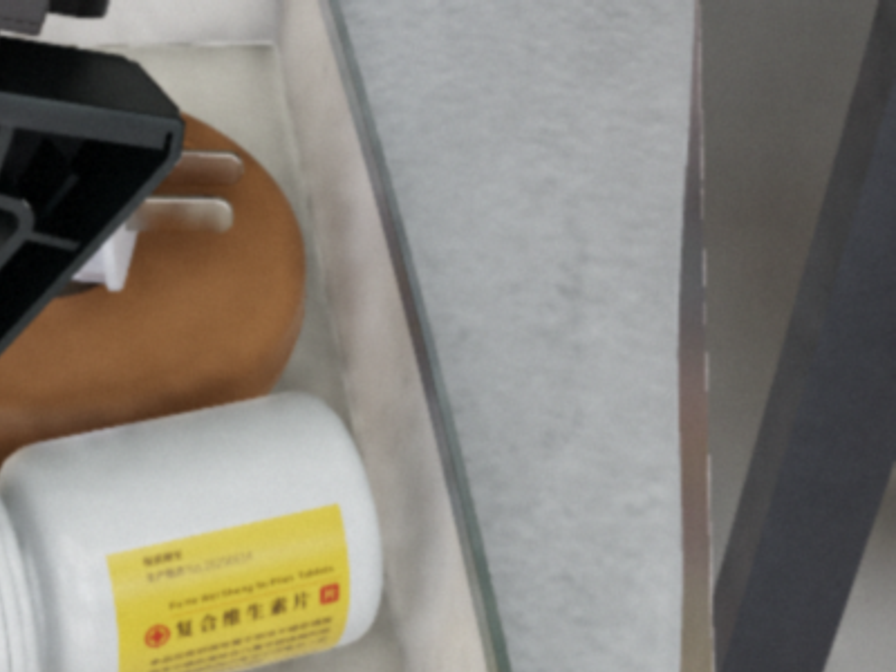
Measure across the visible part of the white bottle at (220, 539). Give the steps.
True size ≈ 4.9 cm
Edges: (13, 586), (373, 505)
Size in the image = √((373 − 13)² + (586 − 505)²) = 369 px
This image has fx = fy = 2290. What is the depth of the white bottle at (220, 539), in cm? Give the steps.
Depth = focal length × true size ÷ size in the image = 2290 × 4.9 ÷ 369 = 30.4 cm
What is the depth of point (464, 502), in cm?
30.1
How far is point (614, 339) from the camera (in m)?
0.391
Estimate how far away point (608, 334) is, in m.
0.392
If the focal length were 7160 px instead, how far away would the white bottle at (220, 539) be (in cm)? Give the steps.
Depth = focal length × true size ÷ size in the image = 7160 × 4.9 ÷ 369 = 95.1 cm
